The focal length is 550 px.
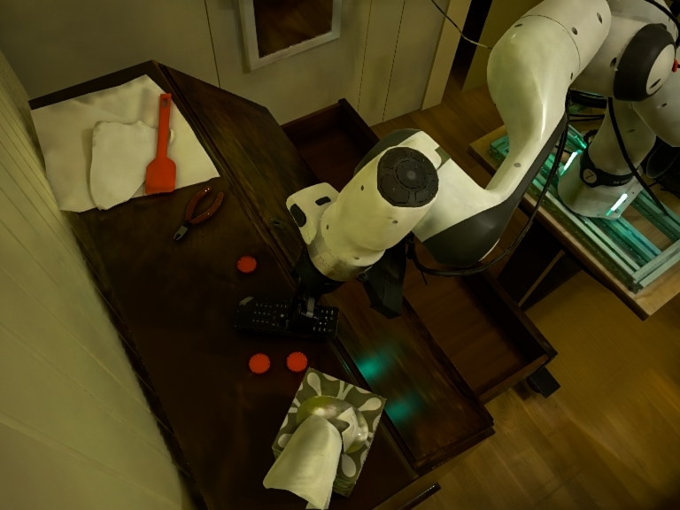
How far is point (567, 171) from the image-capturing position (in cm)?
132.8

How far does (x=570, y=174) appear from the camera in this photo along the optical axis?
1305 millimetres

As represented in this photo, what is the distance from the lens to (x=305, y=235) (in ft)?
2.212

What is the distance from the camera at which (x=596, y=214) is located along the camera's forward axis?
1.304 meters

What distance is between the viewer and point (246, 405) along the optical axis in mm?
825

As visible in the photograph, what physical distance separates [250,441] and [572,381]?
5.008ft

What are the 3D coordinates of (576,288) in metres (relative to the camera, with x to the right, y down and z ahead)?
(0.936, 0.131, 2.164)

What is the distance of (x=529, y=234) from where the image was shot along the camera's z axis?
57.88 inches

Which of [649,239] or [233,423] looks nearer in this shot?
[233,423]

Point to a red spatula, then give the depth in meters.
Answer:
(158, 179), 1.019 meters

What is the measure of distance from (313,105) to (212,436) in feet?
5.590

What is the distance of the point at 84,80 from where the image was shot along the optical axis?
1659 millimetres

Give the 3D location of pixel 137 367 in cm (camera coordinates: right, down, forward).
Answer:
(-35.0, 19.4, 94.9)

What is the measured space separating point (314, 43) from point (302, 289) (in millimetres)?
1434

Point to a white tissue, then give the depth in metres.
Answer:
(311, 469), 0.602 metres

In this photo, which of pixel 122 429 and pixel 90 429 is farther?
pixel 122 429

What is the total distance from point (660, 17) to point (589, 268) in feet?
2.122

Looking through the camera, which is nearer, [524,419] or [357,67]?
[524,419]

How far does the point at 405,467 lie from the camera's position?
790mm
